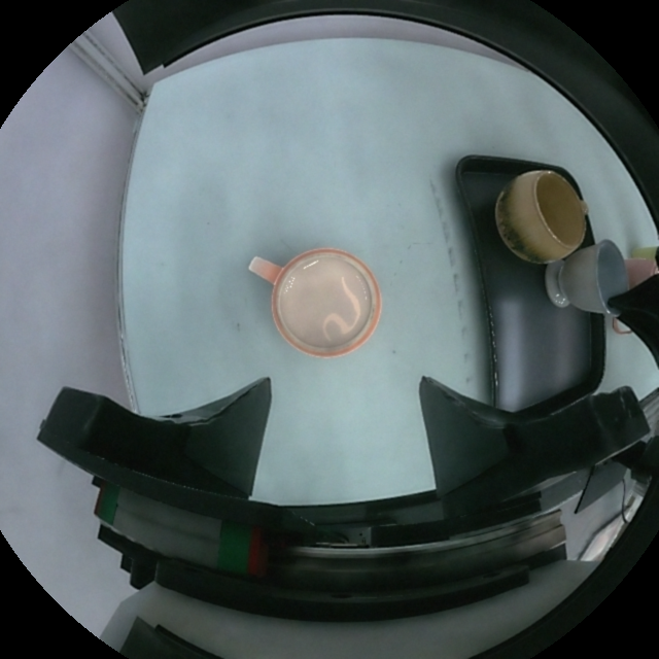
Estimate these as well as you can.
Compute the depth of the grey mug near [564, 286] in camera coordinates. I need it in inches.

9 in.

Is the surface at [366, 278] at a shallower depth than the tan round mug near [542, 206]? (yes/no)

Yes.

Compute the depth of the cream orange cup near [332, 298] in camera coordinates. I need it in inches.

7 in.

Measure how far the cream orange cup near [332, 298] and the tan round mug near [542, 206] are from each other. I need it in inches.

12 in.

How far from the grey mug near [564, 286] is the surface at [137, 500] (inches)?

15 in.

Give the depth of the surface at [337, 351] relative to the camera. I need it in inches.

7 in.

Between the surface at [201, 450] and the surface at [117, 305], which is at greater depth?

The surface at [117, 305].

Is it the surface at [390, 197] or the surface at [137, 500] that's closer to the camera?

The surface at [137, 500].

